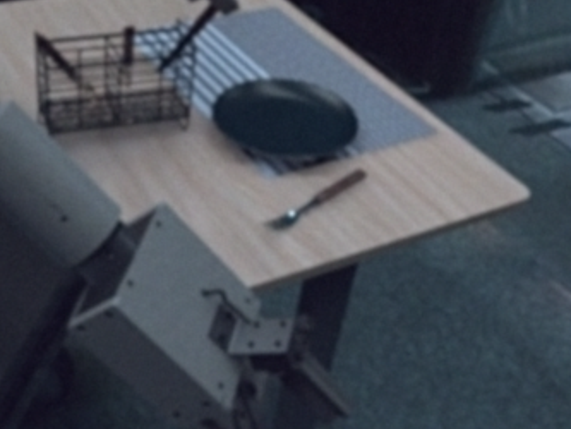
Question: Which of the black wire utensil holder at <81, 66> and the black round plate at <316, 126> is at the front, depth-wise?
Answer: black wire utensil holder

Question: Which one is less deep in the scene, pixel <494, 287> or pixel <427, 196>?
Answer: pixel <427, 196>

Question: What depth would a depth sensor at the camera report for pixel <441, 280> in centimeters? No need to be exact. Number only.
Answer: 205

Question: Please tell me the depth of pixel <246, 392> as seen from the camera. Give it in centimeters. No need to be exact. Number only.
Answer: 48

